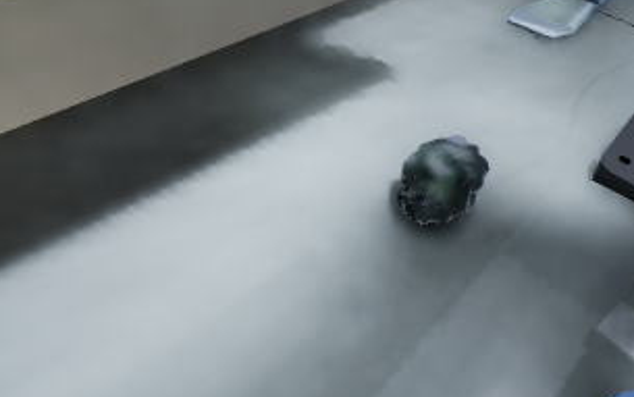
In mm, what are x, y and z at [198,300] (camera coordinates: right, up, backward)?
(-40, -36, -165)

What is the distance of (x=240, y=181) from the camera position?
205 mm

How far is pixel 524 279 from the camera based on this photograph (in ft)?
0.55

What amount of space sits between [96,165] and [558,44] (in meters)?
0.29

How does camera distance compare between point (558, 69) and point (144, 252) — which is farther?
point (558, 69)

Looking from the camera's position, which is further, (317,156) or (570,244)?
(317,156)

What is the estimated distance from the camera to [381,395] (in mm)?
139

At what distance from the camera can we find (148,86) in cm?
25.2

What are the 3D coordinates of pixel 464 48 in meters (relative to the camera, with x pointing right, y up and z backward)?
(0.099, 0.099, -0.291)

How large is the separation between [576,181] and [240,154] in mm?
164

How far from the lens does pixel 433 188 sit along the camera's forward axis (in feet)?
0.57

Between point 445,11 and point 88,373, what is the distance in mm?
309

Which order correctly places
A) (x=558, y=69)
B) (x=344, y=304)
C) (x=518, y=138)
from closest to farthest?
1. (x=344, y=304)
2. (x=518, y=138)
3. (x=558, y=69)

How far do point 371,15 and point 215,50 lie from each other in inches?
4.39

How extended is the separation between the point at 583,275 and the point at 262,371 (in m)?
0.13

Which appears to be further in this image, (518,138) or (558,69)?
(558,69)

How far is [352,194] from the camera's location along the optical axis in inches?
7.88

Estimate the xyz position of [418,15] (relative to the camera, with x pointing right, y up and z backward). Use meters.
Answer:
(0.075, 0.130, -0.320)

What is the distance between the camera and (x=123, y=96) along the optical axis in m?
0.24

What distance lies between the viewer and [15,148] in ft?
0.71

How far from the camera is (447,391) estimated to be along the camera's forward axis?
0.14 m

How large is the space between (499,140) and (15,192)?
219 millimetres

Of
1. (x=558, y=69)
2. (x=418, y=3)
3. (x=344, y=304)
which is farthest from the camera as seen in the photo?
(x=418, y=3)
